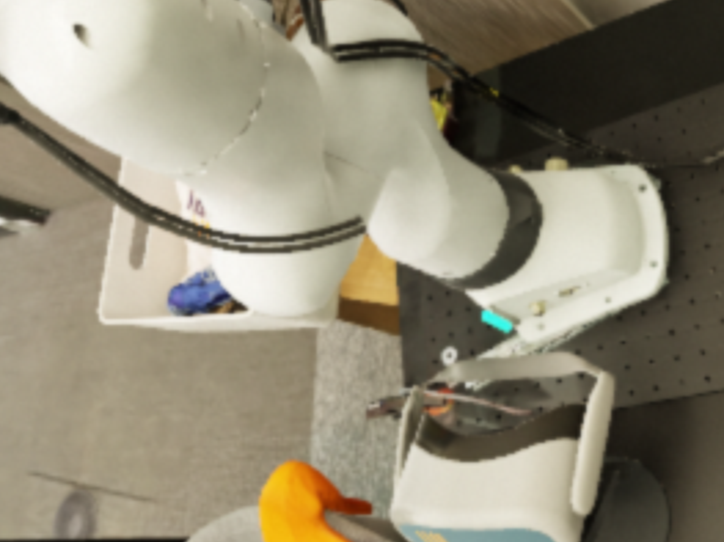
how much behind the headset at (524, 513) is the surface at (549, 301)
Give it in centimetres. 20.0
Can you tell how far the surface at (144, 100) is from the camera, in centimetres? 42.4
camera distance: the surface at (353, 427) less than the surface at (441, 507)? no
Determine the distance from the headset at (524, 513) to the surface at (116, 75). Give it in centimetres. 44.4
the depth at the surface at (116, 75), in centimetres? 40.7
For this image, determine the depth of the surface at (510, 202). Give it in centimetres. 79.4
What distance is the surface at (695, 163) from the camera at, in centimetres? 83.8
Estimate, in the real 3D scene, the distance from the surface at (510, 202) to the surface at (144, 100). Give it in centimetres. 44.2
